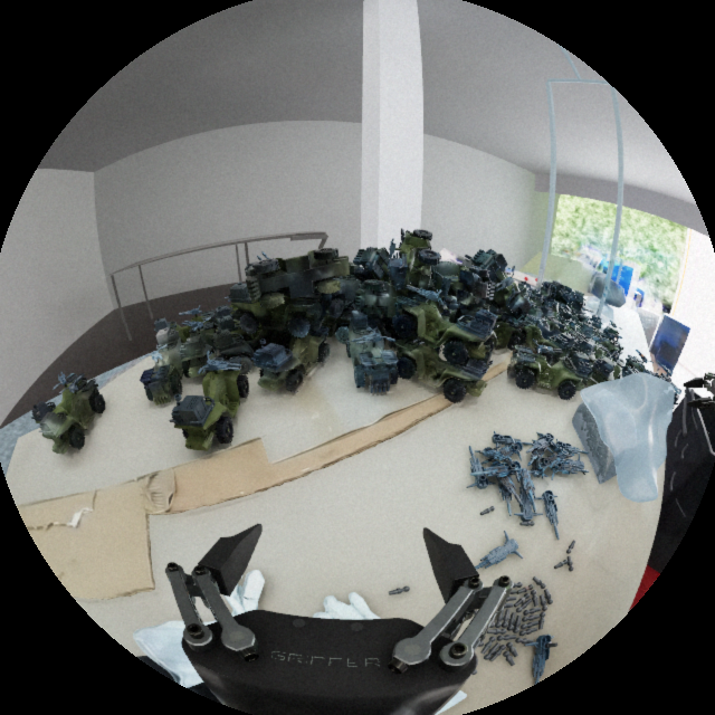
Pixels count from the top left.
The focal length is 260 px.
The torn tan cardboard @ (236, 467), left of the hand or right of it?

left

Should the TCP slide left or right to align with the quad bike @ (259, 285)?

left

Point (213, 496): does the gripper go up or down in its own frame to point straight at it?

down

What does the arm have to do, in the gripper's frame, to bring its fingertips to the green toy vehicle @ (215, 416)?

left: 7.8 inches, up: 1.6 inches, forward: 7.1 inches

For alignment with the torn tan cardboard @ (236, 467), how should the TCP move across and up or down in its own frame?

left: 6.6 inches, down: 1.4 inches

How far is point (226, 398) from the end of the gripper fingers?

~13.7 inches

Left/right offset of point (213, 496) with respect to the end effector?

left: 7.3 inches

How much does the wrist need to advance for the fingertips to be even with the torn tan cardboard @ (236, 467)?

~7.0 inches

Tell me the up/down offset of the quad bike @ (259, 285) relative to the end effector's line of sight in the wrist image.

up: 10.1 inches

